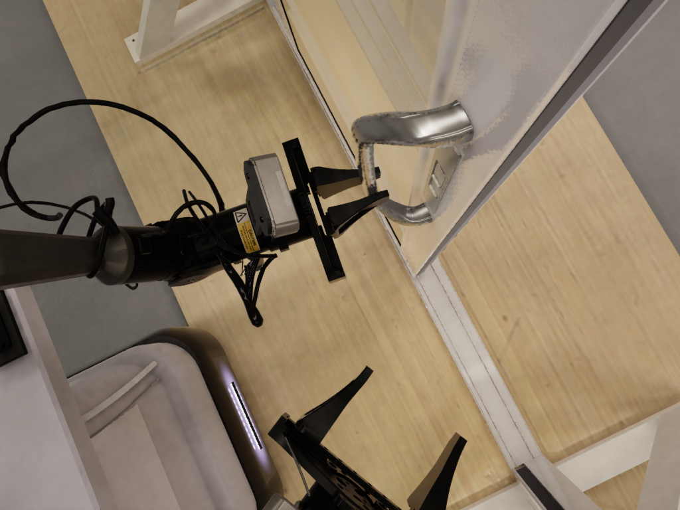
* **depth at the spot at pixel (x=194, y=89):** 1.6 meters.
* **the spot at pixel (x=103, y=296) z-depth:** 1.5 meters.
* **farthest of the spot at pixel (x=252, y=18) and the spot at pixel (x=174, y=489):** The spot at pixel (x=252, y=18).
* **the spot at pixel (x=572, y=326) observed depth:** 1.4 meters.
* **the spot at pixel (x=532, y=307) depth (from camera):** 1.4 meters.
